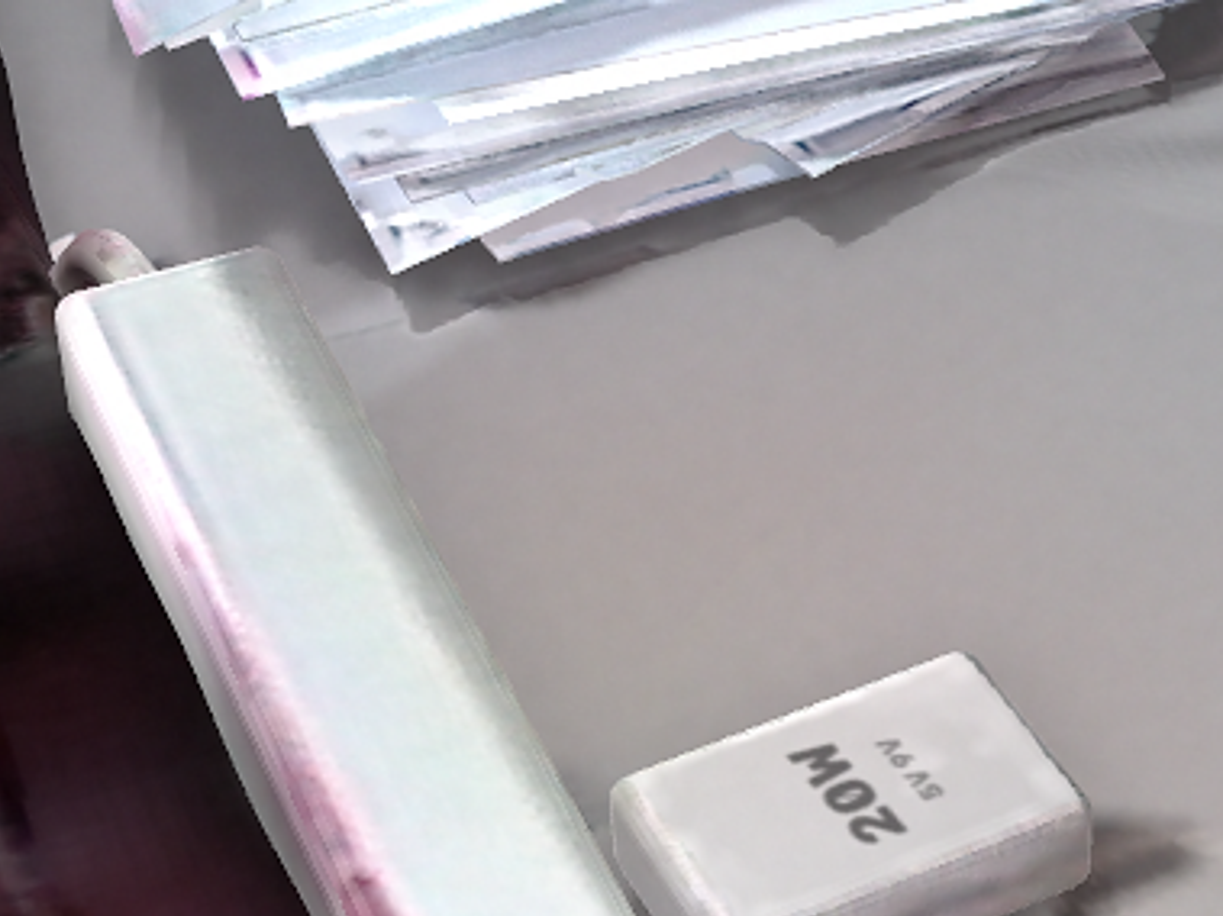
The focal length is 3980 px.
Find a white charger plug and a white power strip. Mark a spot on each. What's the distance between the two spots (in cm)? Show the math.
White charger plug: at (930, 817), depth ≈ 54.5 cm
White power strip: at (285, 472), depth ≈ 58.2 cm
Gap across the image ≈ 10.4 cm
Depth gap = 58.2 − 54.5 = 3.7 cm
Total distance = √(gap across the image² + depth gap²) = √(10.4² + 3.7²) = 11.0 cm
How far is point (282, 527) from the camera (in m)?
0.57
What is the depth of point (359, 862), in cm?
52.9
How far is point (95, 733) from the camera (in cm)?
57.2
